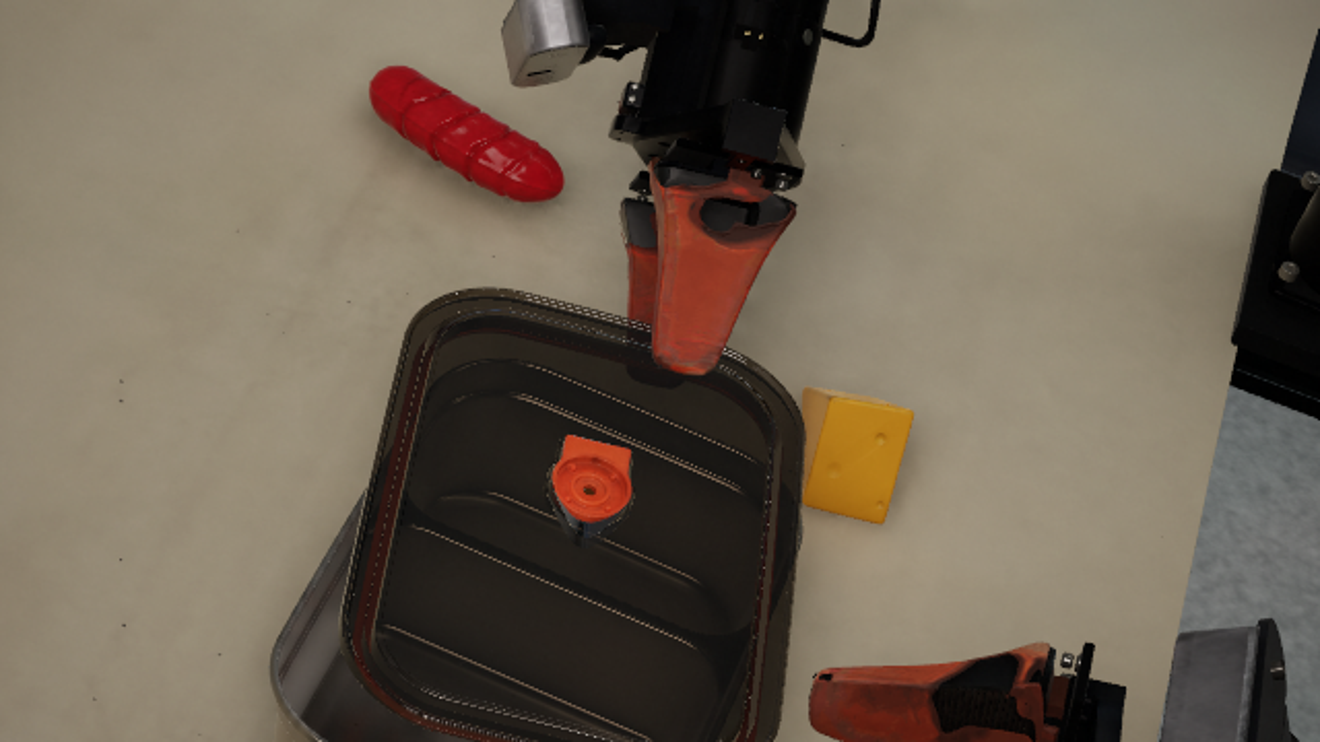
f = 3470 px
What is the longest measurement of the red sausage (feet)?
0.3 feet
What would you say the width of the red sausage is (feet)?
0.1 feet
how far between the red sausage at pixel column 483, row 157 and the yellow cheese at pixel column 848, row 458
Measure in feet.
0.7 feet
